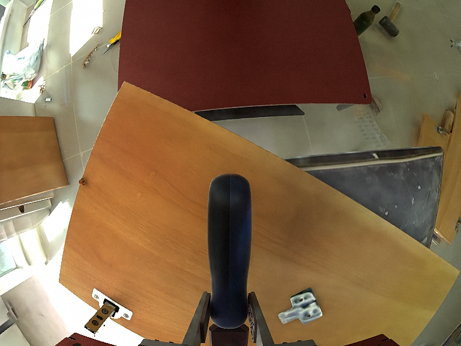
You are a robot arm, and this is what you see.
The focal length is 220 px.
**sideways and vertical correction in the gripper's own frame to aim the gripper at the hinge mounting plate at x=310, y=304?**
right by 9.8 cm and down by 3.6 cm

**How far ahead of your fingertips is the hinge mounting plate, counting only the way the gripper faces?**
4.8 cm

